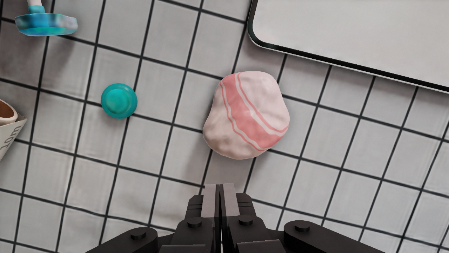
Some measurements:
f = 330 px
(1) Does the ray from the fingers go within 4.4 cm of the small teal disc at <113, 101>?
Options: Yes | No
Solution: No
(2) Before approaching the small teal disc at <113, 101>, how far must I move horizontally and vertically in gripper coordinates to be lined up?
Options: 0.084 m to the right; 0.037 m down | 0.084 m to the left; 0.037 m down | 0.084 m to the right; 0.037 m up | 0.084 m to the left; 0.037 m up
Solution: 0.084 m to the left; 0.037 m up
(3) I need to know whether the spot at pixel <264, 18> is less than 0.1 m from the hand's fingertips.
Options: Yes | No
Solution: No
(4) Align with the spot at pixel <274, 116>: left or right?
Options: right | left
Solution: right
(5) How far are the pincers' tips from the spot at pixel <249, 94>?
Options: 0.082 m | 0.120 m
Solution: 0.120 m
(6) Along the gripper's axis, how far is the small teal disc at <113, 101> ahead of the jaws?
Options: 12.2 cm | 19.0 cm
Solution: 12.2 cm
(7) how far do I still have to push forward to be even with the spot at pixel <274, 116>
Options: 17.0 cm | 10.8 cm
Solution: 10.8 cm
